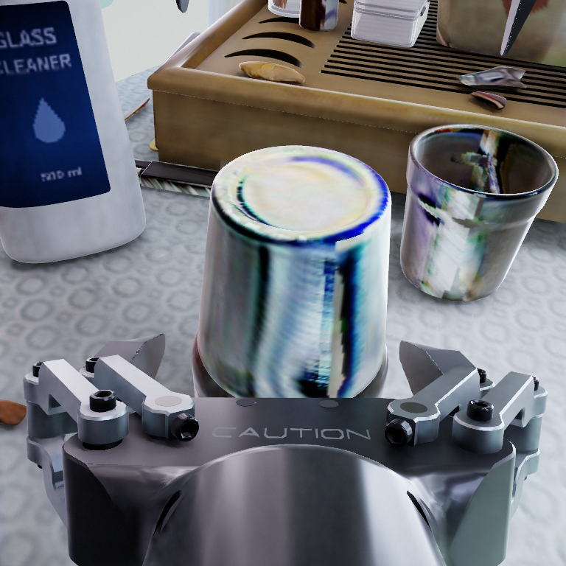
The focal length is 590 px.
(1) Give me the range from the camera to the point at (x=432, y=77).
(A) 0.391 m
(B) 0.735 m
(C) 0.208 m
(D) 1.383 m
Solution: (A)
(2) The cup seen at (x=483, y=217) or the point at (x=411, y=273): which one is nearer the camera?
(A) the cup seen at (x=483, y=217)
(B) the point at (x=411, y=273)
Solution: (A)
(3) How far is the point at (x=474, y=403) from where the picture was taken?
(A) 0.122 m
(B) 0.242 m
(C) 0.031 m
(D) 0.062 m
Solution: (A)
(4) Roughly how far is the cup seen at (x=483, y=217) from the point at (x=32, y=69) in the actual scene?
(A) 0.212 m
(B) 0.313 m
Solution: (A)
(5) I'm trying to figure out if the point at (x=250, y=312) or the point at (x=32, y=69) is closer to the camera. Which?
(A) the point at (x=250, y=312)
(B) the point at (x=32, y=69)
Solution: (A)
(6) camera to the point at (x=161, y=112) distance pls
(A) 0.380 m
(B) 0.701 m
Solution: (A)
(7) How far away from the viewer does the point at (x=449, y=43) sit?
(A) 0.432 m
(B) 0.681 m
(C) 1.074 m
(D) 0.274 m
Solution: (A)
(8) Please give distance of the point at (x=474, y=403) from the point at (x=411, y=273).
(A) 0.204 m
(B) 0.903 m
(C) 0.430 m
(D) 1.898 m
Solution: (A)
